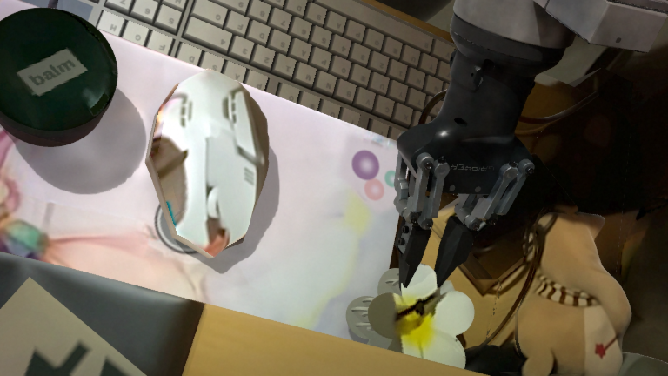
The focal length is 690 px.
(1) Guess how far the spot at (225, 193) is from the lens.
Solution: 48.0 centimetres
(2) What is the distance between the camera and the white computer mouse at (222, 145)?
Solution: 47.6 centimetres
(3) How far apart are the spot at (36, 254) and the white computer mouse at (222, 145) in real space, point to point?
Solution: 14.2 centimetres
